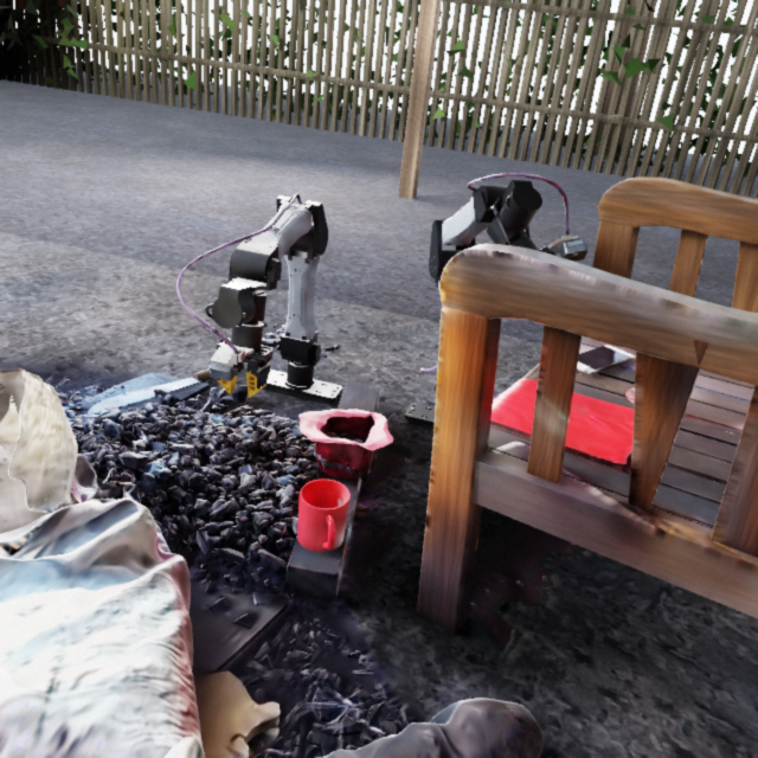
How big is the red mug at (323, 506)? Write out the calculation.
Actual span ≈ 11.5 cm
Opposite edges: (319, 551), (326, 479)
Span in the image = √((326 - 319)² + (551 - 479)²) = 72 px
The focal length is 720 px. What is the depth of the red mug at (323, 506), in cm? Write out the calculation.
Depth = focal length · actual span / span in the image = 720 · 11.5 / 72 = 115.0 cm
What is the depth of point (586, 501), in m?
0.898
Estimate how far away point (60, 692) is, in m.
0.713
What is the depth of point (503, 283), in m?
0.859
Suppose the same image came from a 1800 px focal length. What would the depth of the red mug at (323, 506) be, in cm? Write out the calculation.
Depth = focal length · actual span / span in the image = 1800 · 11.5 / 72 = 287.5 cm
